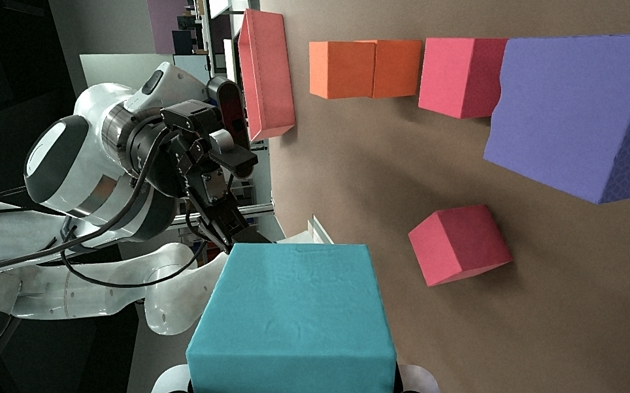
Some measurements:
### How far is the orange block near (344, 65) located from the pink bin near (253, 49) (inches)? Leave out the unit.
24.4

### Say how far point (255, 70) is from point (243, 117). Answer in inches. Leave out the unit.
22.9

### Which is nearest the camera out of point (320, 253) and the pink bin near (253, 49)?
point (320, 253)

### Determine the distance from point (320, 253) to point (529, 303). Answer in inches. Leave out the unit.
10.3

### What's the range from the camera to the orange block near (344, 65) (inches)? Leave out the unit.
15.0

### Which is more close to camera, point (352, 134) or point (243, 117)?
point (243, 117)

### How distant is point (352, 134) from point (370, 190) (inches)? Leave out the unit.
4.4

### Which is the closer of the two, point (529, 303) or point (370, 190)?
point (529, 303)

